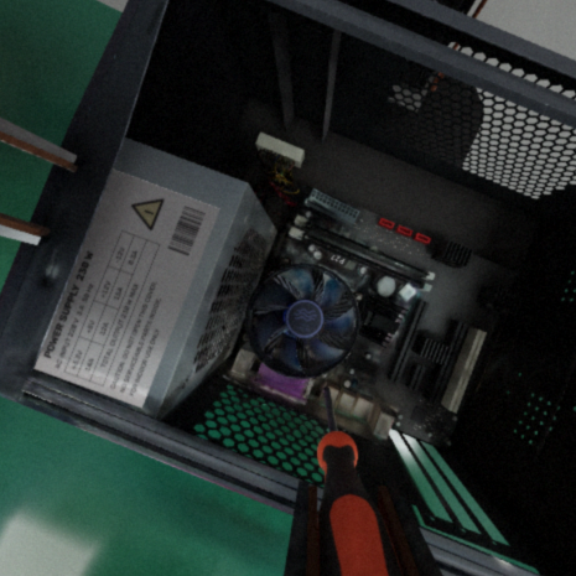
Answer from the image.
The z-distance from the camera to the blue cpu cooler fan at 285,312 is 24.3 centimetres.
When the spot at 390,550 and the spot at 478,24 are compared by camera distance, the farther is the spot at 478,24.
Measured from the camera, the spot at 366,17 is 13.6 centimetres away.
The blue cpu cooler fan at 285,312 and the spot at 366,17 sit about 20.0 centimetres from each other.
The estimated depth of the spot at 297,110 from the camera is 28.7 centimetres.
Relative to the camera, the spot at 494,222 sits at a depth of 28.4 centimetres.
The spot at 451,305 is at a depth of 27.7 centimetres.
